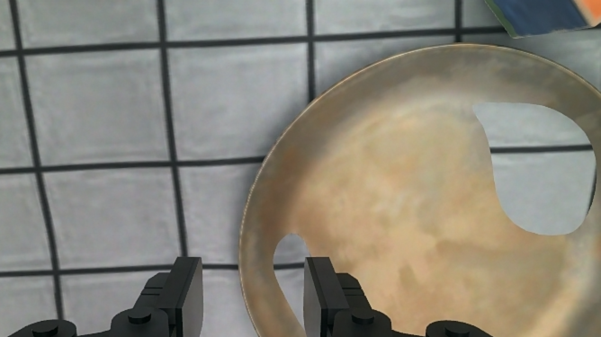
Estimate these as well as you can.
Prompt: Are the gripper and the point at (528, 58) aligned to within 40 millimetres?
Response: No

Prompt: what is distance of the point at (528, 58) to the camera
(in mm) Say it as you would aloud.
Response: One hundred sixty-one millimetres

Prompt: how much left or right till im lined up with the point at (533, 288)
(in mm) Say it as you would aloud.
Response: Right by one hundred millimetres

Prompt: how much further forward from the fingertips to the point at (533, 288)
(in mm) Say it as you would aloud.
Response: Thirty-five millimetres

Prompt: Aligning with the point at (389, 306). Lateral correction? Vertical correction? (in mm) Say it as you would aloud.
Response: Right by forty-nine millimetres, then down by twenty millimetres

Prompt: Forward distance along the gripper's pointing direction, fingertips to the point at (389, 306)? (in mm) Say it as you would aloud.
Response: Thirty-five millimetres

